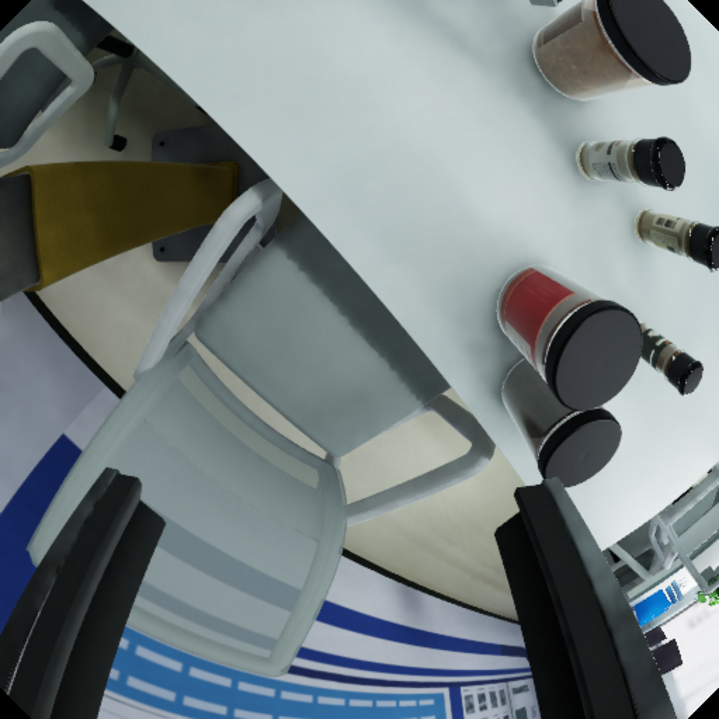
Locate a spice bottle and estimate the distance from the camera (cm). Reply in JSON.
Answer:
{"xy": [653, 231], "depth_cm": 22.5}

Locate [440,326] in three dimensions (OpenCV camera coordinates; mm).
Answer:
(77, -32, 314)

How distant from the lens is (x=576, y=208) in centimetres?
25.2

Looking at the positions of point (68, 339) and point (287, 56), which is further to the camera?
point (68, 339)

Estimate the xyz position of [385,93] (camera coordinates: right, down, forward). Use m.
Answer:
(0.021, -0.217, 0.213)

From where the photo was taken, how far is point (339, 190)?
0.254 m

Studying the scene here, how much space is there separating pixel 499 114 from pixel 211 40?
0.862 feet

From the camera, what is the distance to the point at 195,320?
0.634 m

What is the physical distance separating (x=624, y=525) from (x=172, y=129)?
5.399 ft

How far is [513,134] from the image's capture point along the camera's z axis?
0.224 meters

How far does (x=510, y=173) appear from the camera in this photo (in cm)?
24.2

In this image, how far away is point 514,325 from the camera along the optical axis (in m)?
0.261

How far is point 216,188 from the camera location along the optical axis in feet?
2.482

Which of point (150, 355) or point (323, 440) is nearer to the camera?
point (150, 355)

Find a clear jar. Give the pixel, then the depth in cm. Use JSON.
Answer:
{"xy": [583, 70], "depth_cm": 14.5}

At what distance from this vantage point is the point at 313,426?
70.3 cm

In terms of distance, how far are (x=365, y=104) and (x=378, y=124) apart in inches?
0.81

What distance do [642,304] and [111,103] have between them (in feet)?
4.363

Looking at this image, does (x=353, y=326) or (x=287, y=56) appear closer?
(x=287, y=56)
